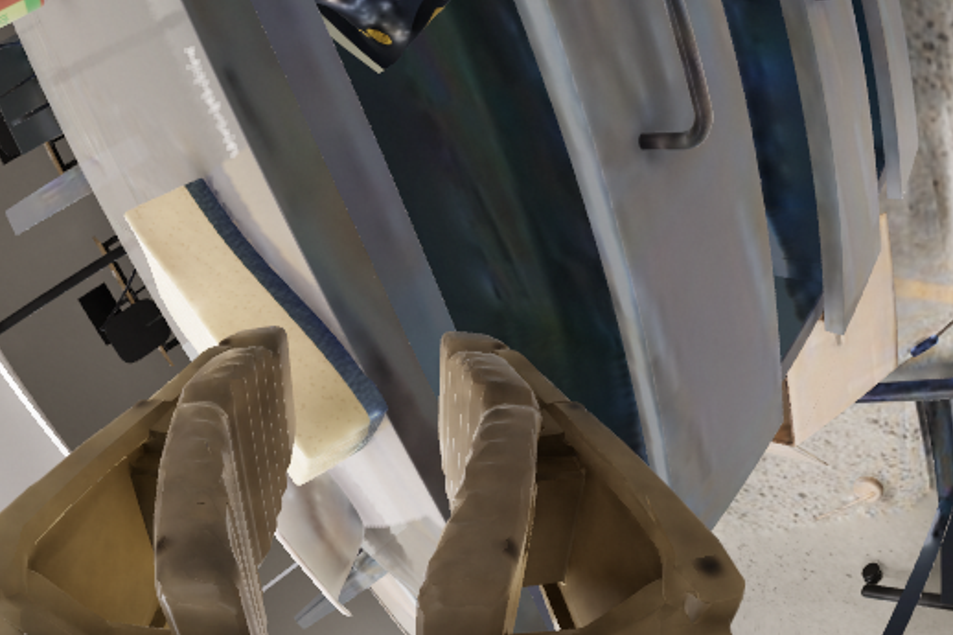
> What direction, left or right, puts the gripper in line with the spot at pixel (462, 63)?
Right
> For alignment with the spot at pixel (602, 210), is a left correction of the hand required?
No
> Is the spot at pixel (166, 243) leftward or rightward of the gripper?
Left
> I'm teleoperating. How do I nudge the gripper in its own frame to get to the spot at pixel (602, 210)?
90 mm to the right; 13 mm up; 109 mm forward
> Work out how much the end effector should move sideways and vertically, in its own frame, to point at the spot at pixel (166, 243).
70 mm to the left; 12 mm up
